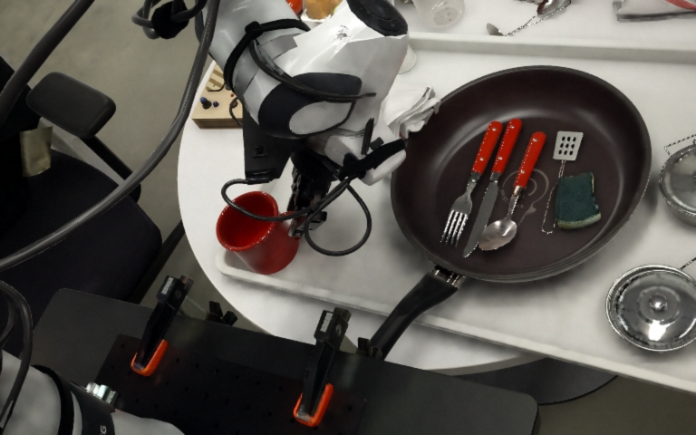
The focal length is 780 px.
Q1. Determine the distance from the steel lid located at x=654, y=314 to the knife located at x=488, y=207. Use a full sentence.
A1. The real-world distance between the steel lid located at x=654, y=314 and the knife located at x=488, y=207 is approximately 9.9 inches.

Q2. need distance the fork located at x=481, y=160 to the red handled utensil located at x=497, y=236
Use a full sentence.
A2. Going straight from the fork located at x=481, y=160 to the red handled utensil located at x=497, y=236 covers 4.5 inches.

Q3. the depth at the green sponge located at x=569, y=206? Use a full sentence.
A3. The green sponge located at x=569, y=206 appears at a camera distance of 36.3 inches.

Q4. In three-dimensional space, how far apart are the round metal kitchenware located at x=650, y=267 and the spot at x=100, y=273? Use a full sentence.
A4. Measured in 3D, the distance from the round metal kitchenware located at x=650, y=267 to the spot at x=100, y=273 is 44.0 inches.

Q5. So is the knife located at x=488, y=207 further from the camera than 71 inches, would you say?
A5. Nope

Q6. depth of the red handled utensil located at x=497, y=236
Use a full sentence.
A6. In this image, the depth of the red handled utensil located at x=497, y=236 is roughly 37.5 inches.

